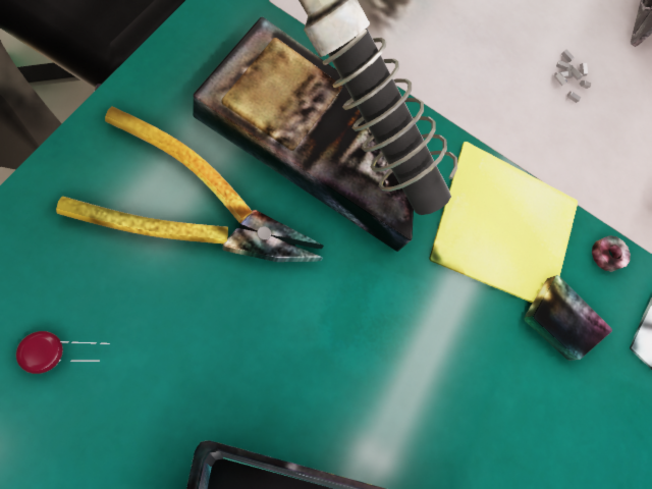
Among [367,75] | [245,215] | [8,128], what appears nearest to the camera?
[367,75]

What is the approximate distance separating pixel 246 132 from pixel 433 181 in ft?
0.35

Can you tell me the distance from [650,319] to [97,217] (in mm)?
338

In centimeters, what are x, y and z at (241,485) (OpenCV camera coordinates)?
(-4.0, 11.5, 25.0)

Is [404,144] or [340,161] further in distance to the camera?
[340,161]

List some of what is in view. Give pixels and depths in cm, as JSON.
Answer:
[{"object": "small ring", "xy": [599, 251], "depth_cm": 34.1}, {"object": "yellow-handled pliers", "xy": [254, 225], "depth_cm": 28.9}, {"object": "soldering iron stand", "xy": [337, 162], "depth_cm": 29.8}, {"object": "red component", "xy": [49, 347], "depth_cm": 24.6}, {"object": "small dark block", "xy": [576, 316], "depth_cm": 31.6}, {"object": "yellow-brown rectangular sponge", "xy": [271, 83], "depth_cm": 30.1}]

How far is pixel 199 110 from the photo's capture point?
0.983 feet

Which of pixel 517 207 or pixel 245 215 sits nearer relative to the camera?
pixel 245 215

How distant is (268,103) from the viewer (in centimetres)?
29.6

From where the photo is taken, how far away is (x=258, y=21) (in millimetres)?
317

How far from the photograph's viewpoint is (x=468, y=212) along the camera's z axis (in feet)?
1.09

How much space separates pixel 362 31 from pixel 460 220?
14.1cm

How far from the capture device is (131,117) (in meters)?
0.29

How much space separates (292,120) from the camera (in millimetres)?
296

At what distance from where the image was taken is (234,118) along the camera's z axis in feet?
0.96

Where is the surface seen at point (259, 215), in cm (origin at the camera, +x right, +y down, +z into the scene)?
(-3.7, -1.6, 29.1)

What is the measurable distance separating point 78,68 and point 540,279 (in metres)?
0.64

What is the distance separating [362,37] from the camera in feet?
0.77
